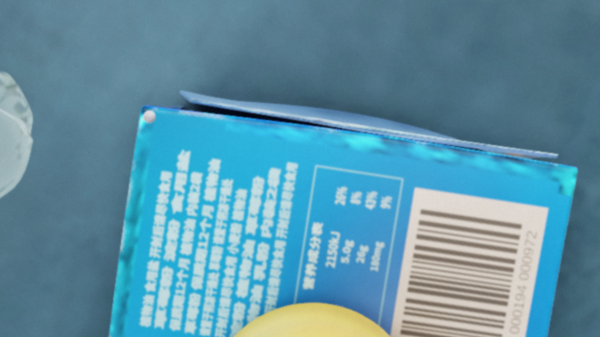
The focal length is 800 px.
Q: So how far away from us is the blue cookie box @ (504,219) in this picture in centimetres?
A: approximately 17.3 centimetres
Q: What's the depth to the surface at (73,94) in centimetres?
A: approximately 21.9 centimetres
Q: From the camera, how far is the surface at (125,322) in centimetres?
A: approximately 17.6 centimetres
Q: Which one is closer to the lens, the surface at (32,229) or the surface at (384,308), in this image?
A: the surface at (384,308)
